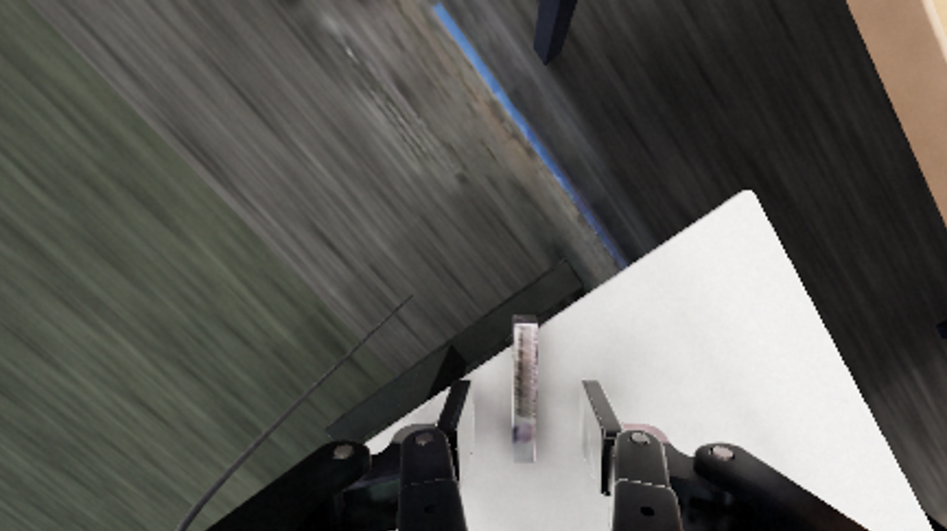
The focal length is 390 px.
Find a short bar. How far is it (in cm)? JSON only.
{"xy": [523, 337], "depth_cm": 13.5}
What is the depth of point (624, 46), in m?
0.734
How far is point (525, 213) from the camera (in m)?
0.821
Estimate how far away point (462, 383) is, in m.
0.137
